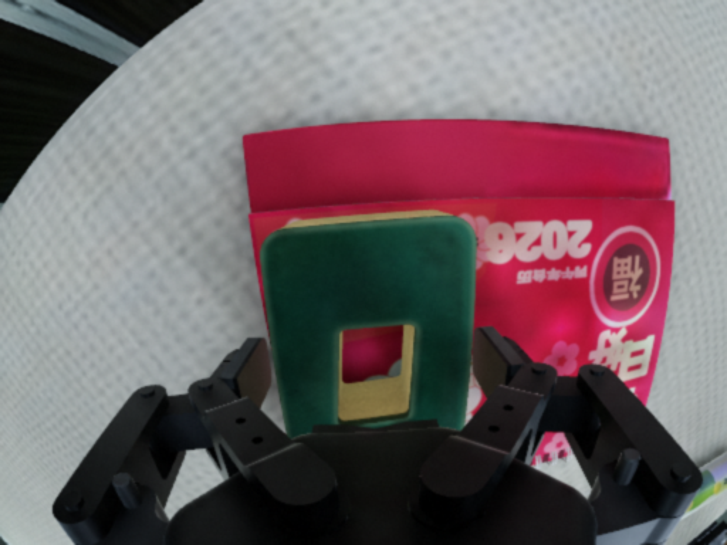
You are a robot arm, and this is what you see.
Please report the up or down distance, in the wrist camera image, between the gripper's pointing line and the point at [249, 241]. 0.044 m up.
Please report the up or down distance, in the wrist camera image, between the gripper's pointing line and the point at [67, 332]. 0.008 m down.
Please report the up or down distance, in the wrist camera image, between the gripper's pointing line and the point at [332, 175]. 0.071 m up.
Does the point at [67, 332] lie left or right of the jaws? Left.
